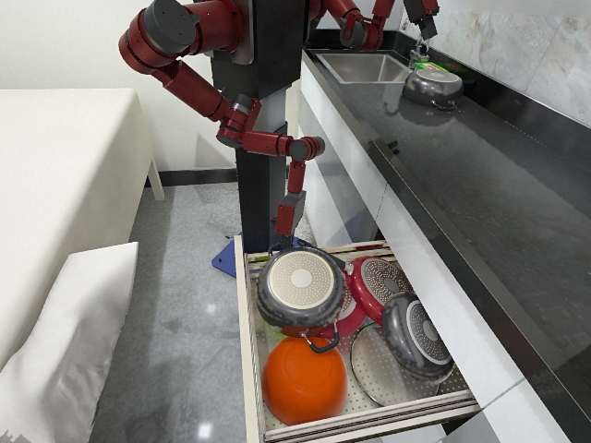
What's the depth of point column 564, row 200 in this frame? A rough figure will do. -> 0.77 m
Kindly provide the distance between the steel sink at pixel column 392, row 72 and point column 408, row 126. A rough figure will do. -> 0.81 m
Of the chrome tap at pixel column 416, row 58 and point column 581, row 178, which lies nearer to the camera? -> Point column 581, row 178
Is it point column 361, row 113 or the steel sink at pixel column 392, row 72 that's farther from the camera? -> The steel sink at pixel column 392, row 72
Not the pixel distance, the real one: how far is the chrome tap at pixel column 416, row 58 from point column 365, row 125? A rough figure will do. -> 0.80 m
What's the camera depth reading for point column 365, row 125? A rough figure will do. -> 1.00 m
